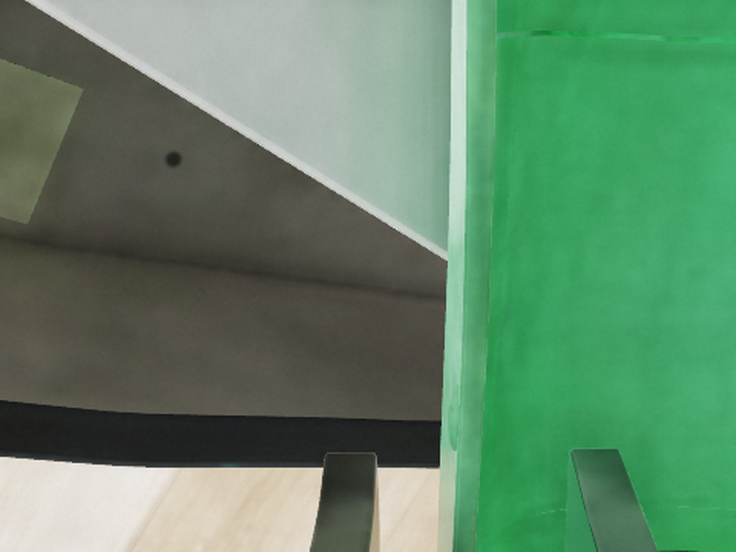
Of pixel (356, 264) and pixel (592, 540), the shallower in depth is pixel (592, 540).
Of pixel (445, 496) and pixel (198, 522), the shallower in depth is pixel (445, 496).
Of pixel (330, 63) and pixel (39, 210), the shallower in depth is pixel (330, 63).
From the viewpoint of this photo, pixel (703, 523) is 18.9 cm away.
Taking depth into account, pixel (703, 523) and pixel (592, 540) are 6.8 cm apart.
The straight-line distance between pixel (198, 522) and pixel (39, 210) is 61.9 cm.
